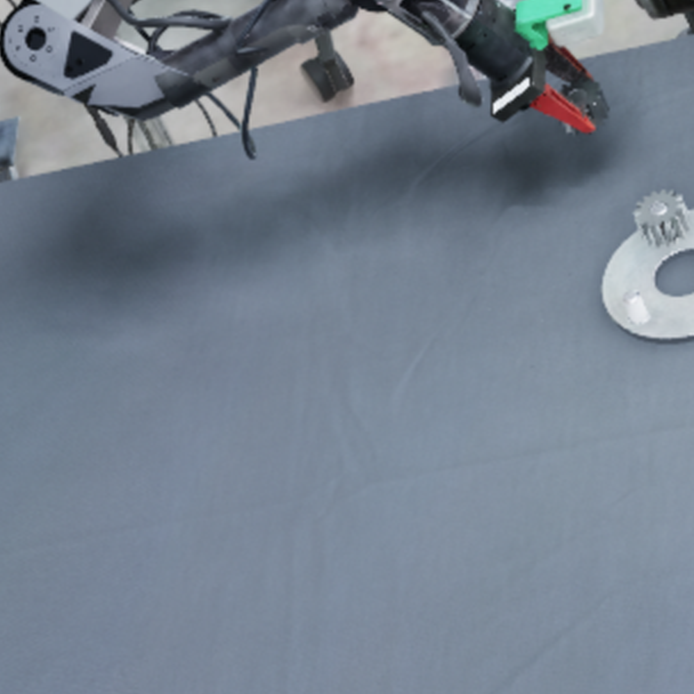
spatial distance the silver gear at (676, 218) to the point at (565, 252):
0.4 feet
the silver carrier plate at (628, 304) camera depth:
8.5 feet
the point at (370, 252) z-depth:
9.1 feet
depth to the silver gear at (676, 218):
8.7 feet
the point at (647, 220) depth value:
8.7 feet
camera depth of the point at (345, 238):
9.2 feet
